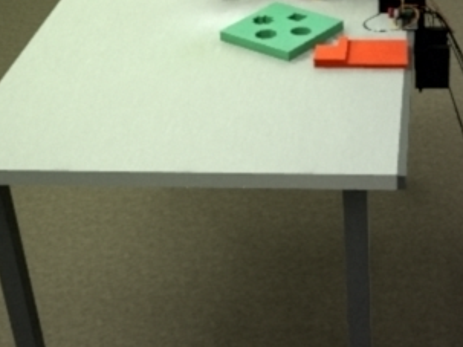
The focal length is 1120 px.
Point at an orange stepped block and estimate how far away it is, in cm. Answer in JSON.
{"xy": [390, 51], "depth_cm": 209.7}
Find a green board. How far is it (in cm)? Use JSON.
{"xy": [292, 40], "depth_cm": 212.5}
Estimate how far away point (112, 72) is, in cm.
207.9
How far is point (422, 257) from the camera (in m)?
2.80
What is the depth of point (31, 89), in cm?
202.9
